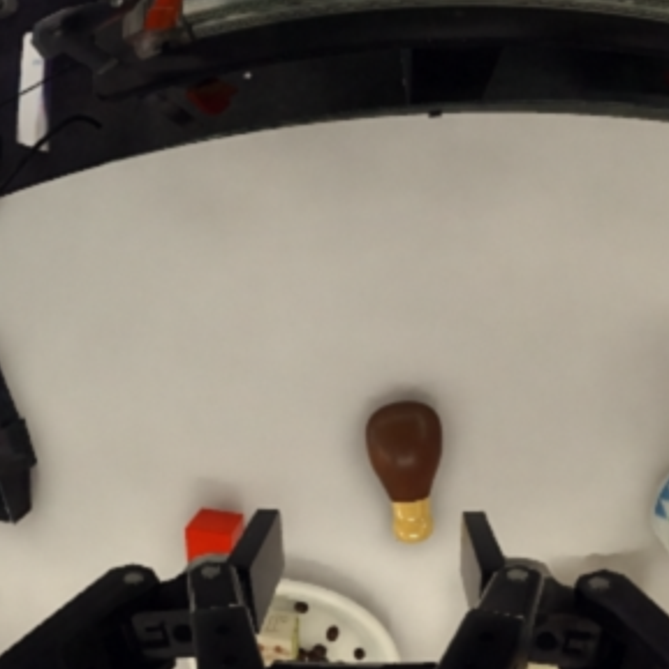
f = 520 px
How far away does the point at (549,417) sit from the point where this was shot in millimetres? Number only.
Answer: 277
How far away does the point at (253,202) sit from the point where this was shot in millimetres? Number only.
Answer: 287
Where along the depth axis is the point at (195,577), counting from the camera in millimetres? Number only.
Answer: 106
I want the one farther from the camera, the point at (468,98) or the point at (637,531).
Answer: point at (468,98)
